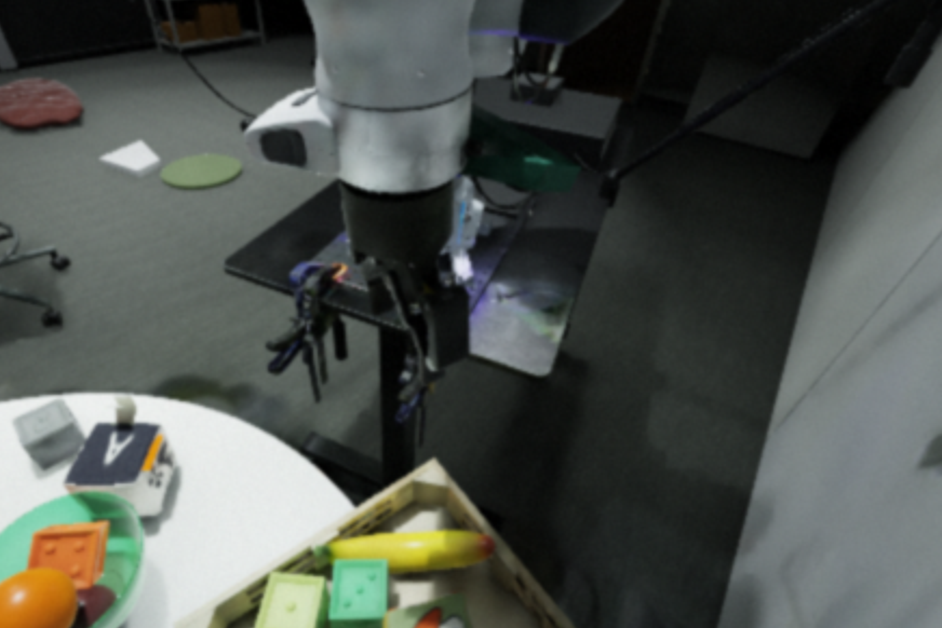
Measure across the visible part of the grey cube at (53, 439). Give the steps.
Physical span ≈ 7.3 cm
Endpoints: (37, 408), (63, 459)
Span in pixels = √((63 - 37)² + (459 - 408)²) = 57 px
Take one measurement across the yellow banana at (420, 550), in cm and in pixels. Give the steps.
Physical span ≈ 17.3 cm
Endpoints: (326, 556), (494, 547)
Span in pixels = √((494 - 326)² + (556 - 547)²) = 168 px
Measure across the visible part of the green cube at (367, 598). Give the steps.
Physical span ≈ 5.4 cm
Endpoints: (331, 598), (388, 598)
Span in pixels = 388 - 331 = 57 px
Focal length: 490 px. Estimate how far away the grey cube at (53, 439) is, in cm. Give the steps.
Distance = focal length × physical span / span in pixels = 490 × 7.3 / 57 = 62.8 cm
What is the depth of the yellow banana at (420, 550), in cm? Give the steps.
Distance = focal length × physical span / span in pixels = 490 × 17.3 / 168 = 50.5 cm
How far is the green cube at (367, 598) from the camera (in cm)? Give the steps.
Distance = focal length × physical span / span in pixels = 490 × 5.4 / 57 = 46.4 cm
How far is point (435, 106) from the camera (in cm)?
24.8
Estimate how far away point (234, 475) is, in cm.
61.8
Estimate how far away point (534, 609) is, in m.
0.503
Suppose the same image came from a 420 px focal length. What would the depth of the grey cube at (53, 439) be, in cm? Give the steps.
Distance = focal length × physical span / span in pixels = 420 × 7.3 / 57 = 53.8 cm
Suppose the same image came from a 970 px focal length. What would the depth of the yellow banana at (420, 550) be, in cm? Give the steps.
Distance = focal length × physical span / span in pixels = 970 × 17.3 / 168 = 99.9 cm
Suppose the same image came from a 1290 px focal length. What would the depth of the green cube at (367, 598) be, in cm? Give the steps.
Distance = focal length × physical span / span in pixels = 1290 × 5.4 / 57 = 122.2 cm
